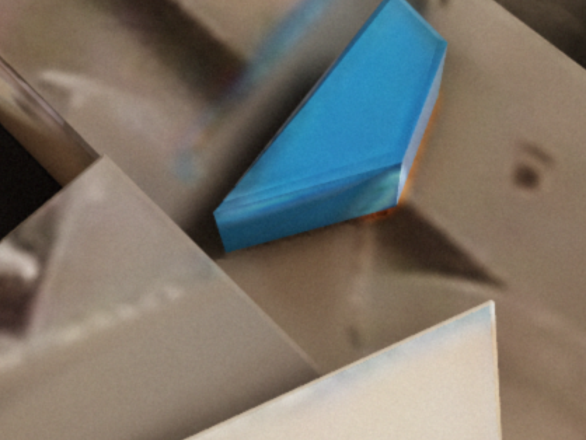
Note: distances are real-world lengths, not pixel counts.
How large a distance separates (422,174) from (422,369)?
66 mm

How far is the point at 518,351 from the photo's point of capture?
16.3cm

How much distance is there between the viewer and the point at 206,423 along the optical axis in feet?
0.445

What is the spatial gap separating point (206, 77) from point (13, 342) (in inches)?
2.61

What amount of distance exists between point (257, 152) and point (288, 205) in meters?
0.024

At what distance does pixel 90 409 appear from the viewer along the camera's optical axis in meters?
0.137

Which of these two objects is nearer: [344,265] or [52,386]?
[52,386]

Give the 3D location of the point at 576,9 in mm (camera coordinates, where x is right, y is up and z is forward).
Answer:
(86, 64, 294)

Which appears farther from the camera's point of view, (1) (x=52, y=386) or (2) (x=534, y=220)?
(2) (x=534, y=220)

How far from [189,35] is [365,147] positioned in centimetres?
5.2

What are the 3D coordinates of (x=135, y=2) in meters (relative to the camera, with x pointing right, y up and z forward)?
(-0.031, 0.043, 0.191)

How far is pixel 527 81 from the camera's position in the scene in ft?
0.594

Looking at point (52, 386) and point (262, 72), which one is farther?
point (262, 72)

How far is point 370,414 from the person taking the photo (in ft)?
0.370

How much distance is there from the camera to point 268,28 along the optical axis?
187 mm

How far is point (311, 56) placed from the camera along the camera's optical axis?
0.185 meters

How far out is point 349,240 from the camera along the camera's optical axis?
0.171 metres
